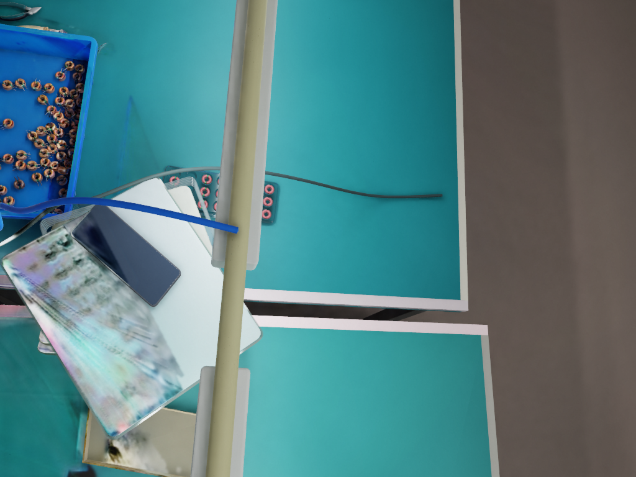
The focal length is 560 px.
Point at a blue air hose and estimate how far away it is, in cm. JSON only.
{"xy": [110, 202], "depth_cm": 68.3}
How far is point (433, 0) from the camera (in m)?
1.601
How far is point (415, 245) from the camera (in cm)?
140.4
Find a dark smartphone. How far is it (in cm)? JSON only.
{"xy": [89, 233], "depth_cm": 99.5}
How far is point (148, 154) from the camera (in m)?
1.318
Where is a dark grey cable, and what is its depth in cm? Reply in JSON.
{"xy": [345, 190], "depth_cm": 132.8}
